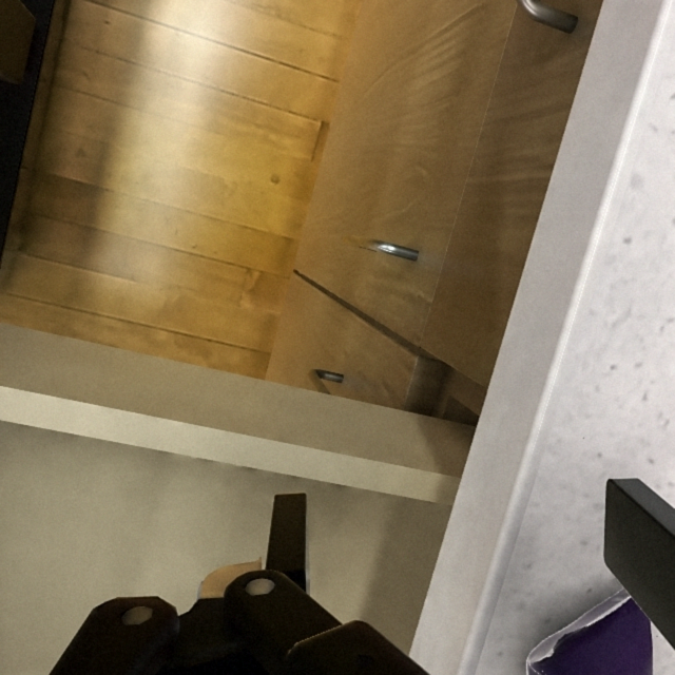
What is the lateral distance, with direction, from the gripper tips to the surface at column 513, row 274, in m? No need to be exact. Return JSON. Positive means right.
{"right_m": 0.06}
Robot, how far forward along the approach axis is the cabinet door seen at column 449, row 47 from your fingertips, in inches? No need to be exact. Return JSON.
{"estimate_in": 14}
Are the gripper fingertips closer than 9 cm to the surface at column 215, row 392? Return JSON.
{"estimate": false}
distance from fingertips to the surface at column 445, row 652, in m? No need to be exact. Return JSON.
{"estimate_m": 0.09}
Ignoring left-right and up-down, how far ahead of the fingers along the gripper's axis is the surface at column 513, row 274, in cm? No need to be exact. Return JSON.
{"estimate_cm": 15}
